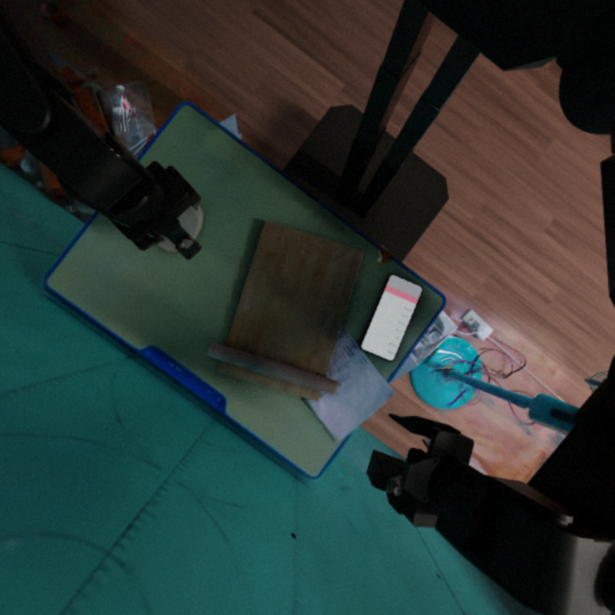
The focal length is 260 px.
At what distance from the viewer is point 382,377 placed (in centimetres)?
50.8

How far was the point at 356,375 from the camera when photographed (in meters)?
0.50

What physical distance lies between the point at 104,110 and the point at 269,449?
5.526ft

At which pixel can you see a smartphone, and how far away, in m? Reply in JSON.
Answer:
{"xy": [386, 323], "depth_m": 0.499}

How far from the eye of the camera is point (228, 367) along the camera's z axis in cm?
47.9

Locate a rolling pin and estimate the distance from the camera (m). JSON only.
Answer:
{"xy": [256, 363], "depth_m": 0.454}

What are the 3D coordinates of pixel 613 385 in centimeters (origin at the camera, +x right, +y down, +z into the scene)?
(35.9, 9.2, 29.9)

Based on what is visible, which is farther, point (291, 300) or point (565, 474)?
point (291, 300)

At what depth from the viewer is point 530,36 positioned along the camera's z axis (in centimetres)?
23.0

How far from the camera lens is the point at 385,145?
1.03m

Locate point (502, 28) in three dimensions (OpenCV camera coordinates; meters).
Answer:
(0.181, -0.259, 0.237)

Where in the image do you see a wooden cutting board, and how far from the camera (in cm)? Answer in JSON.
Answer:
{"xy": [305, 336], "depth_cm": 48.4}

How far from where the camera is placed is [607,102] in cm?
23.1

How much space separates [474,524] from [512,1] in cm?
46.0

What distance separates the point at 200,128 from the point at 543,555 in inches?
28.49

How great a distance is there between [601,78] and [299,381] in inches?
19.29

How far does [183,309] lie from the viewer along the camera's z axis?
1.620 feet

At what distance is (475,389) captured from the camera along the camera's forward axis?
4.150 ft

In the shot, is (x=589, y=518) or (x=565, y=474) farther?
(x=565, y=474)

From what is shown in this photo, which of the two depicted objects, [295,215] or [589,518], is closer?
[589,518]
